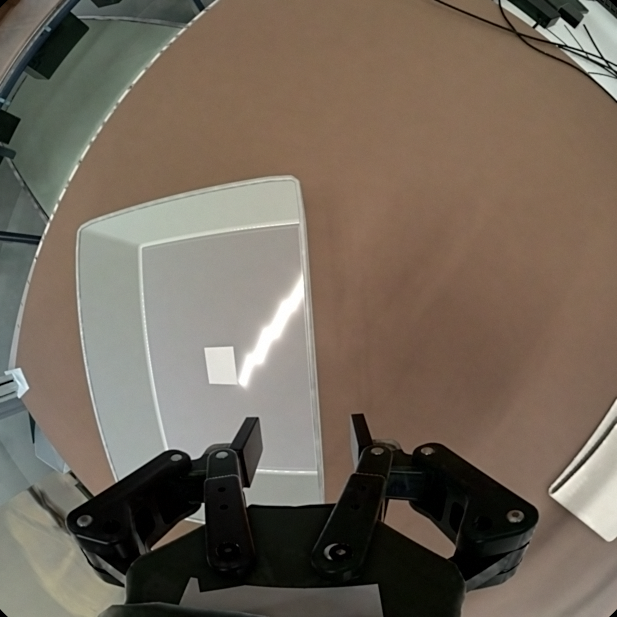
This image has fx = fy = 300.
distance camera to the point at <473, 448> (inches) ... 12
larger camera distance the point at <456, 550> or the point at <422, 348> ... point at <422, 348>
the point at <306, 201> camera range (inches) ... 12
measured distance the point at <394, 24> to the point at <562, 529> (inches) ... 34
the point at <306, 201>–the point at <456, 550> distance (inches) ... 12
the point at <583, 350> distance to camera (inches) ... 11
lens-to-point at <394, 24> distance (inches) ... 11
